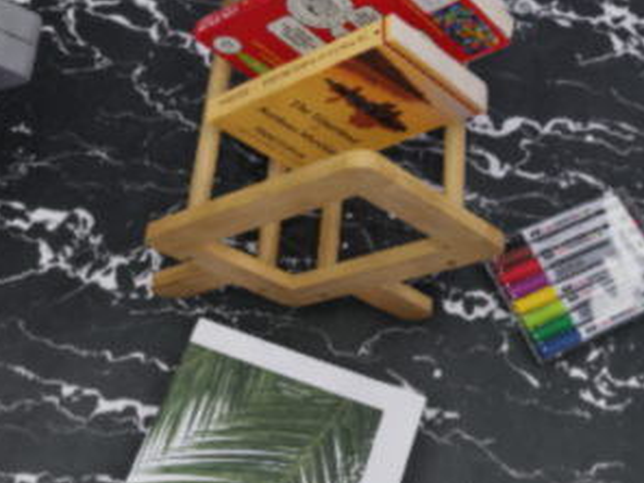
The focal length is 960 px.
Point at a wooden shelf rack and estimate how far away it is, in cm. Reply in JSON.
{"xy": [183, 229], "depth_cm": 62.6}
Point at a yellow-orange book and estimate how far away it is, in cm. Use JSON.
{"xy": [301, 112], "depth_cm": 69.0}
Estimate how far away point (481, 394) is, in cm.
73.5
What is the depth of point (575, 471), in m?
0.717
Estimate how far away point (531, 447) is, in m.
0.721
